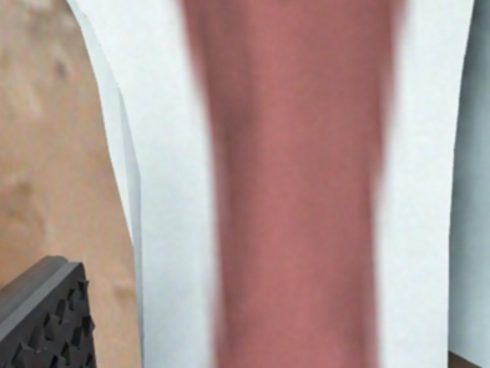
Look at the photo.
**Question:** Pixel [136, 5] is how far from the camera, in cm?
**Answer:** Its depth is about 8.7 cm.

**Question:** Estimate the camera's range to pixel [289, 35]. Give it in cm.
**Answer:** About 8.9 cm from the camera.

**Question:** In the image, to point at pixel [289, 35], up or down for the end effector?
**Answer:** Move up in the image.

